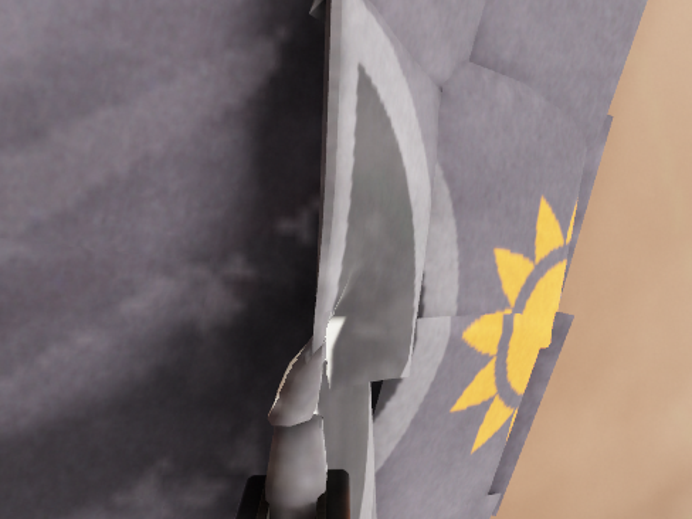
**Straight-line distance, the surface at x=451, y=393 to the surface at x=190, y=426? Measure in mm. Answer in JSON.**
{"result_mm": 84}

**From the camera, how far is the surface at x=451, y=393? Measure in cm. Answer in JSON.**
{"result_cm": 23.8}

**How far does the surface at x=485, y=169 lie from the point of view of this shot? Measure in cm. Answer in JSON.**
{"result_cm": 22.6}

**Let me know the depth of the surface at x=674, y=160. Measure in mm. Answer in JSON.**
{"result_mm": 321}

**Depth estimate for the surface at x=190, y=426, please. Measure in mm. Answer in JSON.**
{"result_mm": 227}

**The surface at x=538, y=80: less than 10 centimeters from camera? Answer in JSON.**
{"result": false}

